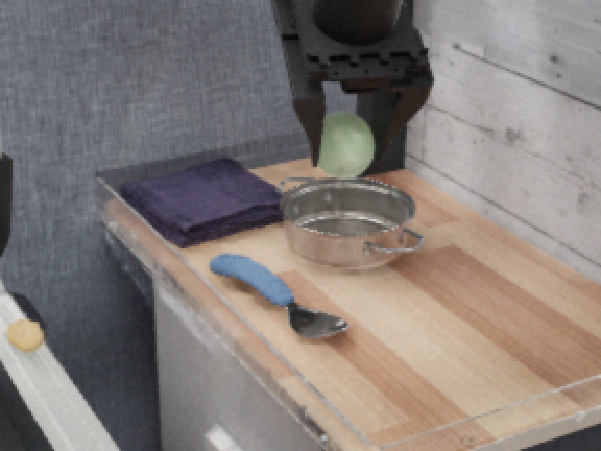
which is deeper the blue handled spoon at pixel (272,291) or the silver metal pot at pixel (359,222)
Probably the silver metal pot.
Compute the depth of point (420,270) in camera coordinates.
About 798 millimeters from the camera.
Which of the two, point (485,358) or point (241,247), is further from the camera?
Point (241,247) is the more distant one.
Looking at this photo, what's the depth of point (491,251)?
826 millimeters.
